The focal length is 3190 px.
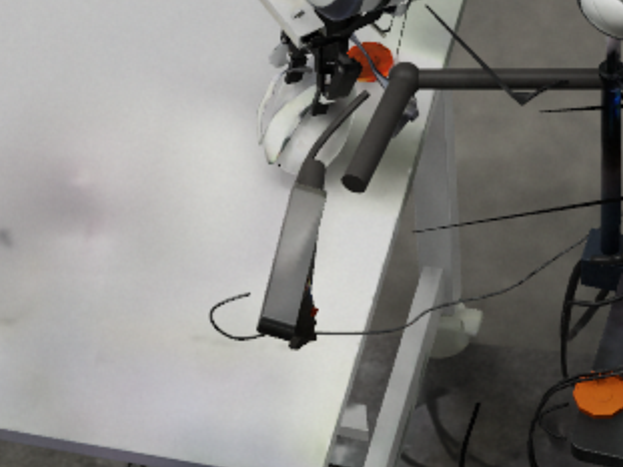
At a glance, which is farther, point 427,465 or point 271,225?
point 427,465

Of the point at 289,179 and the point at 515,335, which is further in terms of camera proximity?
the point at 515,335

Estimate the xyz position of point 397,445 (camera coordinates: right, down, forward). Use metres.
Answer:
(0.118, 0.291, 4.367)

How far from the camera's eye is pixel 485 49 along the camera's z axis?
503.1cm

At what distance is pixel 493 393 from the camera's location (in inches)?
181.64

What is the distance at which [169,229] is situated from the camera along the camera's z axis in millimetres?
3893

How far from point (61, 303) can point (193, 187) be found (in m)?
0.232

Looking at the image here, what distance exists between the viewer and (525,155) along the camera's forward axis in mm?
4890

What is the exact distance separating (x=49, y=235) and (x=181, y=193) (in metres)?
0.171

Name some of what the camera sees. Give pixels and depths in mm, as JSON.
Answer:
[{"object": "orange cap", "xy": [613, 391], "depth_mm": 3684}]

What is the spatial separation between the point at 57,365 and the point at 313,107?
0.436 metres

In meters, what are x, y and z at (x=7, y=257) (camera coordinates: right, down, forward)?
(-0.371, 0.029, 3.882)

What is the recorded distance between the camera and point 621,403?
367.2 cm

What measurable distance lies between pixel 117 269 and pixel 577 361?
1009 mm

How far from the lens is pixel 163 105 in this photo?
4.019m

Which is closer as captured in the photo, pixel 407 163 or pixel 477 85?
pixel 477 85

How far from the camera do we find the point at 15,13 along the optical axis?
4135 millimetres

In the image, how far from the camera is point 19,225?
391.2 centimetres
